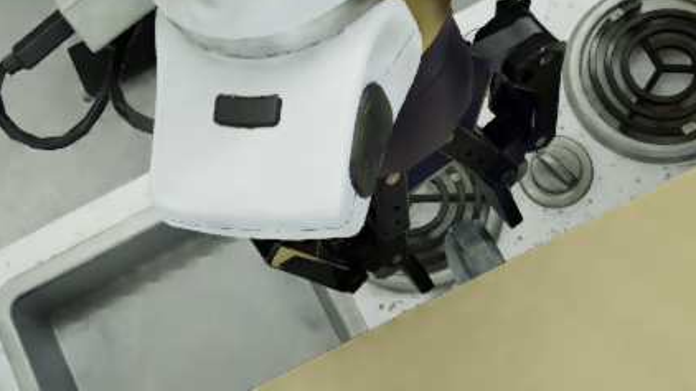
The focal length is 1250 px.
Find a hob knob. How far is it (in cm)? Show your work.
Location: (563, 162)
Edges: (531, 169), (582, 169)
Size in pixels = 582 − 531 = 51 px
Actual size ≈ 3.6 cm
Distance = focal length × actual size / size in pixels = 1250 × 3.6 / 51 = 88.2 cm
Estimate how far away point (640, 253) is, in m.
0.48
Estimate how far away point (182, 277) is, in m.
1.01
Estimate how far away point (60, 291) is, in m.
0.99
